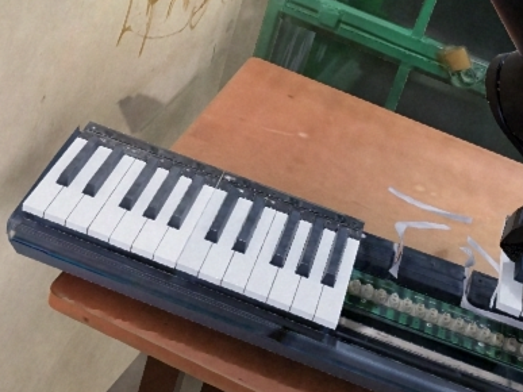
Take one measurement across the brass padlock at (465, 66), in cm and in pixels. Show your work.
Physical size ≈ 6.6 cm
Endpoints: (454, 48), (478, 85)
Size in pixels = √((478 − 454)² + (85 − 48)²) = 44 px
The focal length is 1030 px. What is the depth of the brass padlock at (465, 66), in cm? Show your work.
Distance from the camera = focal length × physical size ÷ size in pixels = 1030 × 6.6 ÷ 44 = 154.5 cm
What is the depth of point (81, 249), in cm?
104.3
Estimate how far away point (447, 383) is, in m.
0.996
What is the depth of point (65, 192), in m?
1.060
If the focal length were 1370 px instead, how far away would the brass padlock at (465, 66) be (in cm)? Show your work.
Distance from the camera = focal length × physical size ÷ size in pixels = 1370 × 6.6 ÷ 44 = 205.5 cm
